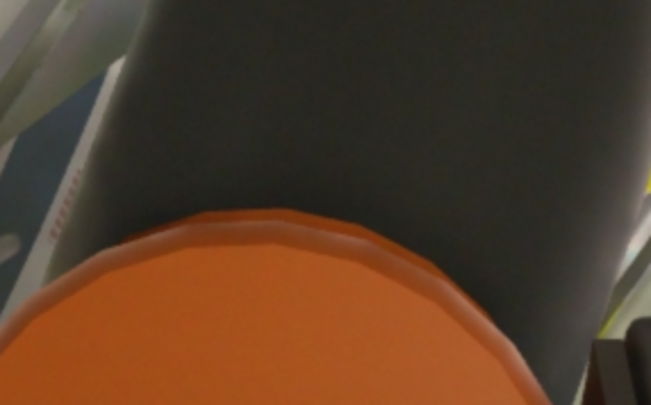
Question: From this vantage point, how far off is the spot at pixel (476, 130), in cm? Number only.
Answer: 13.5

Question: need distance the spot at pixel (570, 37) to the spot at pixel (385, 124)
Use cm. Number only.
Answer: 2.1

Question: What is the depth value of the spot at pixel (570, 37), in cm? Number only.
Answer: 14.3

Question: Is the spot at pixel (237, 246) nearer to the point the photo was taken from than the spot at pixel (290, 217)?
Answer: yes

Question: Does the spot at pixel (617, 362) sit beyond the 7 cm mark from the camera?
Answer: yes

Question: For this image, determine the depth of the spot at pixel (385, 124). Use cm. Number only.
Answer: 13.3

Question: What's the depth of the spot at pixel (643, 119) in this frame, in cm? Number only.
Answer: 14.9

